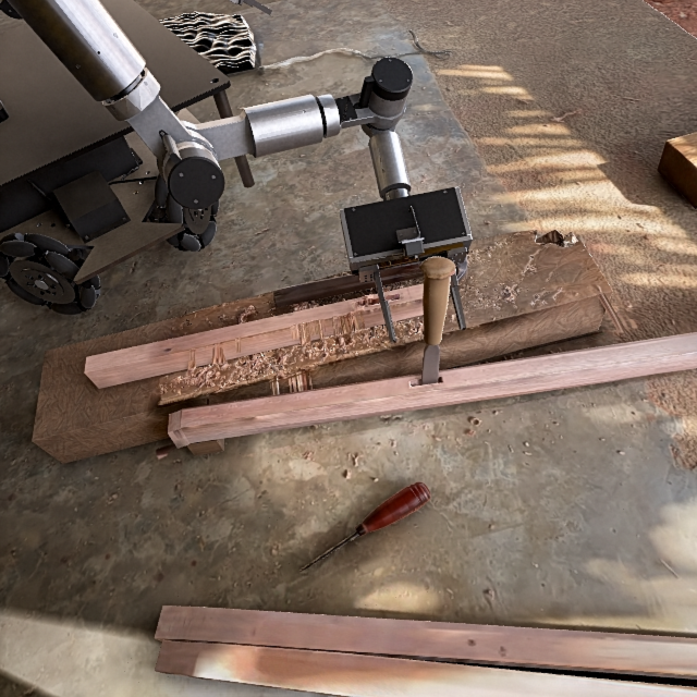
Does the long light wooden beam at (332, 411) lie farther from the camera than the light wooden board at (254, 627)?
Yes

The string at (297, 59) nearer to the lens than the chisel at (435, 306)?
No

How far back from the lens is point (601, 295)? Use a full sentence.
The distance from the camera to point (601, 295) is 78.6cm.

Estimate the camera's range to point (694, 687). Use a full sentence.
The camera is separated from point (694, 687) by 55.7cm.

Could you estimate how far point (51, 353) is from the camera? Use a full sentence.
The depth of point (51, 353) is 86.3cm.

